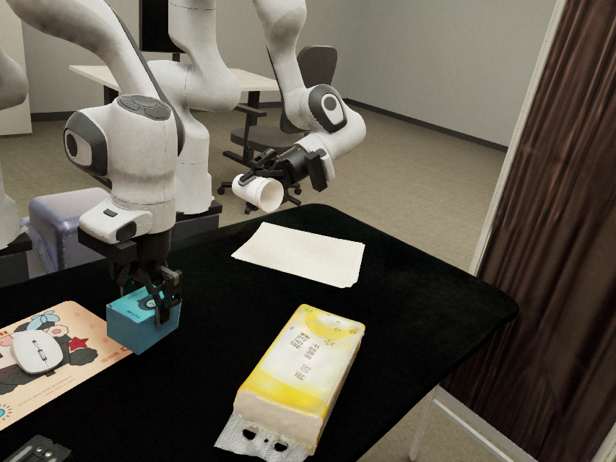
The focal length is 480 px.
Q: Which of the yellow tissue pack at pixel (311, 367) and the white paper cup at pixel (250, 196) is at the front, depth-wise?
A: yellow tissue pack
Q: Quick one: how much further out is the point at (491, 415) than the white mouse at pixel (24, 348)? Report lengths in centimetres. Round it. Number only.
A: 58
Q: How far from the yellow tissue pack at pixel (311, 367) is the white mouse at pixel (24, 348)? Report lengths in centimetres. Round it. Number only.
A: 46
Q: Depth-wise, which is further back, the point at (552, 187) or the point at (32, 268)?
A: point at (32, 268)
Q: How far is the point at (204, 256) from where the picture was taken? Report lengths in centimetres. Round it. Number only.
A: 118
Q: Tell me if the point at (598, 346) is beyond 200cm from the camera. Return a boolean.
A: false
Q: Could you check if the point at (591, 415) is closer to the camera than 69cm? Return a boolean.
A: false
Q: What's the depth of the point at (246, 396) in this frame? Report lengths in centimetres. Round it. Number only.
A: 70
